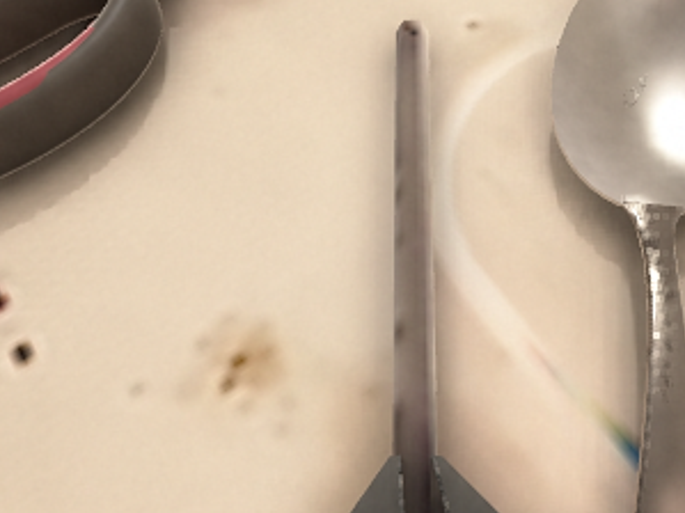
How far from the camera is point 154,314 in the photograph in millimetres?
101

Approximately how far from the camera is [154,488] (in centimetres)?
8.7

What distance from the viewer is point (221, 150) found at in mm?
116

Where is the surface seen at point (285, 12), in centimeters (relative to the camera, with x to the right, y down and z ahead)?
(-1.2, -5.5, 13.2)

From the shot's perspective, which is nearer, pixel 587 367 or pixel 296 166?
pixel 587 367

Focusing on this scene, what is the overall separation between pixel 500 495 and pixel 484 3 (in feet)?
0.35

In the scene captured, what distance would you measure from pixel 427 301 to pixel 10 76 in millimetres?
105

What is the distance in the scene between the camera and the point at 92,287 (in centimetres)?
10.4

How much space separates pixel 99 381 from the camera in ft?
0.32

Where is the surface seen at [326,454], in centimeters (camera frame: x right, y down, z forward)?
(-0.2, 3.3, 8.7)

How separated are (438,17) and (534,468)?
0.326 feet

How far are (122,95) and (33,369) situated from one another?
0.191 ft

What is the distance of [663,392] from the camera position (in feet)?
0.24

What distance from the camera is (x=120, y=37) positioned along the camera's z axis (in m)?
0.12

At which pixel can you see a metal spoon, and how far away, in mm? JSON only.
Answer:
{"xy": [658, 28], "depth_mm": 112}

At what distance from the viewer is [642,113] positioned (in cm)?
10.9

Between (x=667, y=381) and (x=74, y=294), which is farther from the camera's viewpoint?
(x=74, y=294)
